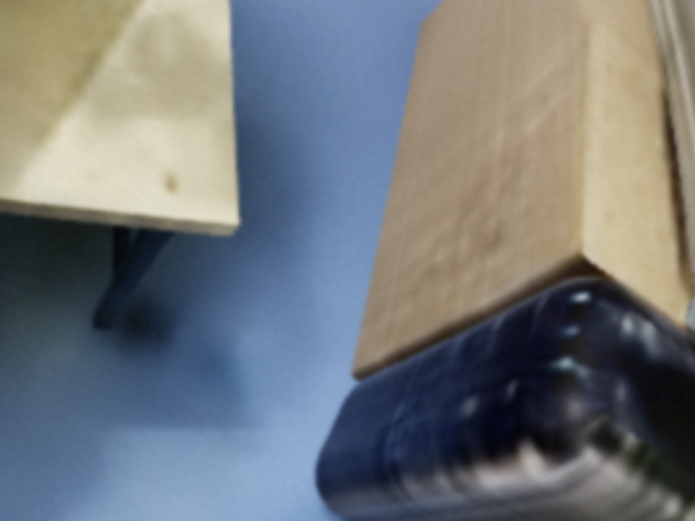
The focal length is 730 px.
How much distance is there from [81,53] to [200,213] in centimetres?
19.2

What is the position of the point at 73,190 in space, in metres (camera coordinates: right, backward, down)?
(-0.230, -0.583, -0.056)

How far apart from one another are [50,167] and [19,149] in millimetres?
32

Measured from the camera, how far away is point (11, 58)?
1.951 ft

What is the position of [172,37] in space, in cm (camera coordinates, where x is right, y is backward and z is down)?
(-17.4, -68.6, -21.9)

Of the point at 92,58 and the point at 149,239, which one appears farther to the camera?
the point at 149,239

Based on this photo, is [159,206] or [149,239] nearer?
[159,206]

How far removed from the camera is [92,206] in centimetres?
58.6

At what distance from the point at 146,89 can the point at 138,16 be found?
8.7 centimetres

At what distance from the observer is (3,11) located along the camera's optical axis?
0.606 m

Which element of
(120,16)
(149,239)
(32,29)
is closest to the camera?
(32,29)

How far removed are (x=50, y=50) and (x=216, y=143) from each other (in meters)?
0.180

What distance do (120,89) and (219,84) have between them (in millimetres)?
101

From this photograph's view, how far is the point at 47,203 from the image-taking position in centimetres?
56.8

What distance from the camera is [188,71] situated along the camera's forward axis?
0.681 m

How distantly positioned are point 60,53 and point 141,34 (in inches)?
3.39

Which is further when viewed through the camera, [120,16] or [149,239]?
[149,239]

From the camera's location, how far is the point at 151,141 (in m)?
0.635

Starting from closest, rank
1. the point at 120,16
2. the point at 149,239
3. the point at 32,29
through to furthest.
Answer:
the point at 32,29 → the point at 120,16 → the point at 149,239

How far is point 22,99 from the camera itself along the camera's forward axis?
58.7 cm

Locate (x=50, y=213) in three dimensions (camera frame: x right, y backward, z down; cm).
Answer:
(-25.0, -58.2, -3.6)

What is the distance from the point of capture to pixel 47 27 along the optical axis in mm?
623

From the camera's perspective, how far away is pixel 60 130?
23.44 inches
